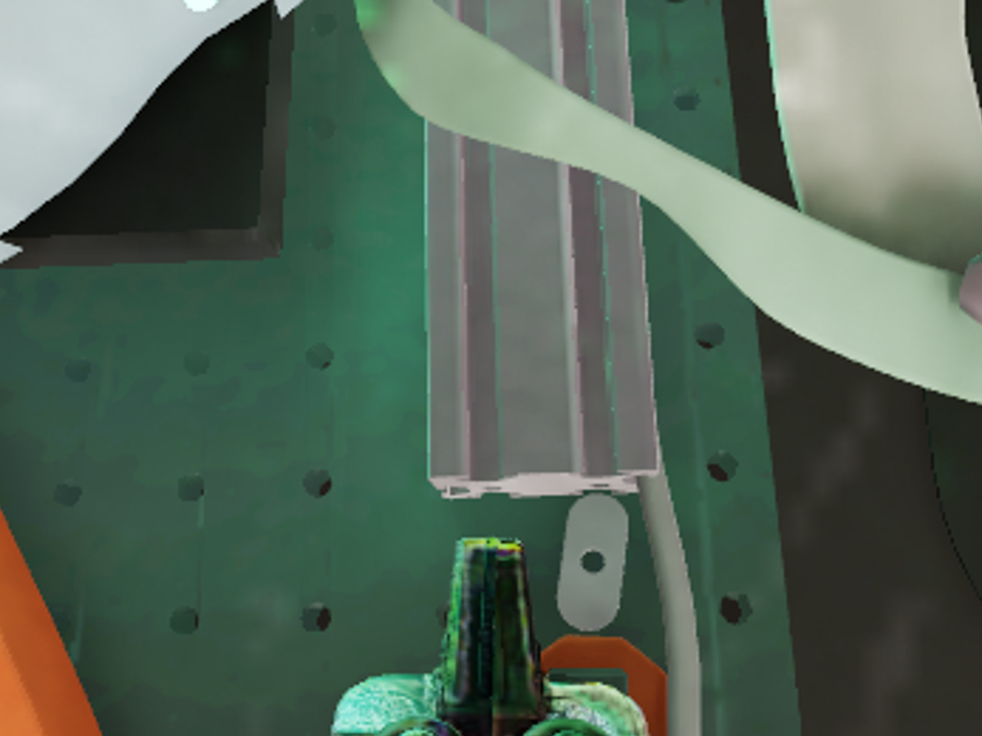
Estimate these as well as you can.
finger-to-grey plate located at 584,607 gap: 32 millimeters.
